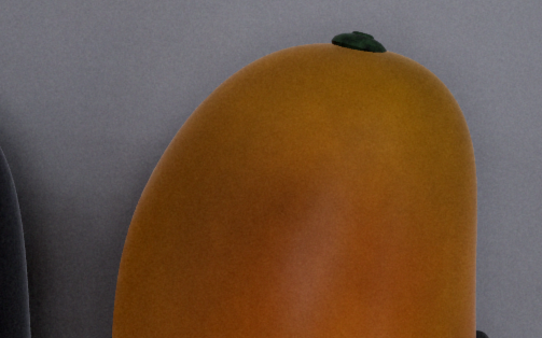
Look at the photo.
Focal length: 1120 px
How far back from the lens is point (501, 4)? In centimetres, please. about 23.1 cm
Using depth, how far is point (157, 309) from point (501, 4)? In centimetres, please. about 10.6 cm
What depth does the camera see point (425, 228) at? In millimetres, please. about 168 mm
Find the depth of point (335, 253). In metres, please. about 0.163 m
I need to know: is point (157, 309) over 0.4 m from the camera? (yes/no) no
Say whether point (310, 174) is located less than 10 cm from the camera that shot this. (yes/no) no
